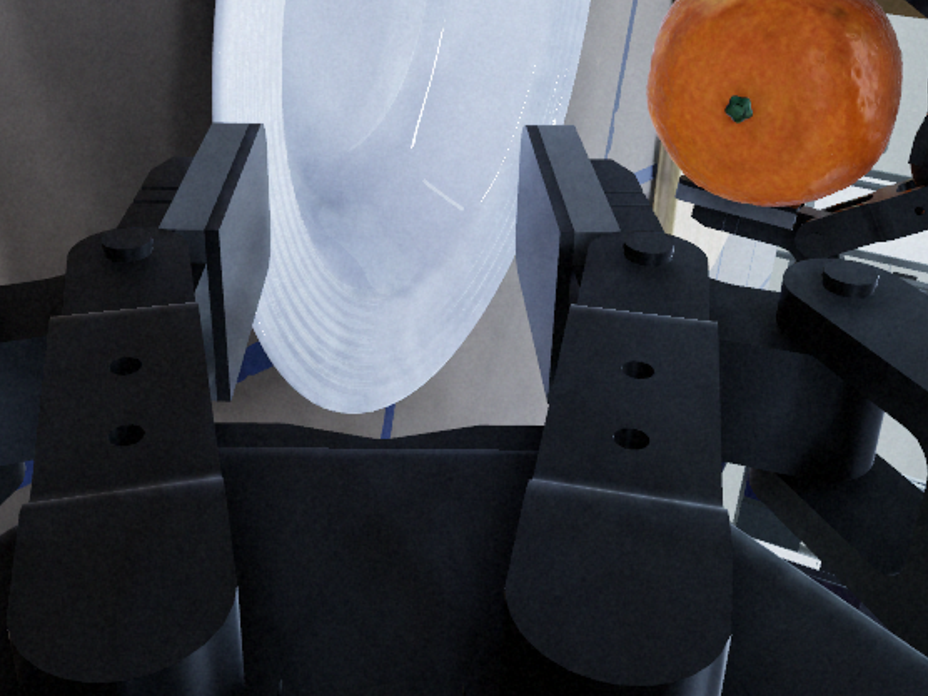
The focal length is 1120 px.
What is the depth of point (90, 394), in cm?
8.2
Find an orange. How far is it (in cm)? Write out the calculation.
Pixel: (738, 127)
Endpoints: (649, 70), (899, 104)
Apparent size = sqrt((899 - 649)^2 + (104 - 70)^2) = 252 px
Real size ≈ 7.2 cm
Distance from the camera = focal length * real size / apparent size = 1120 * 7.2 / 252 = 32.0 cm
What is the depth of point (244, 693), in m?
0.064
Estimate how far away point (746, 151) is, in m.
0.323
